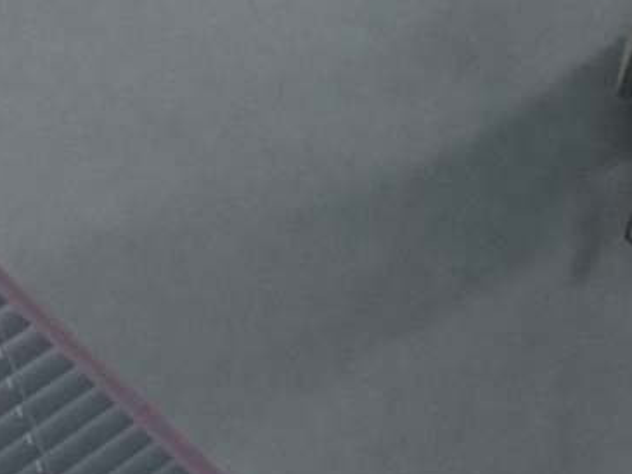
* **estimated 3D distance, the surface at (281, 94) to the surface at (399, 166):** 2.2 in.
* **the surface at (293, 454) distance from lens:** 19.5 in.
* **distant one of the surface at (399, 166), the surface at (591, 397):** The surface at (399, 166).
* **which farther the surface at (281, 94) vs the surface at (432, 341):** The surface at (281, 94).
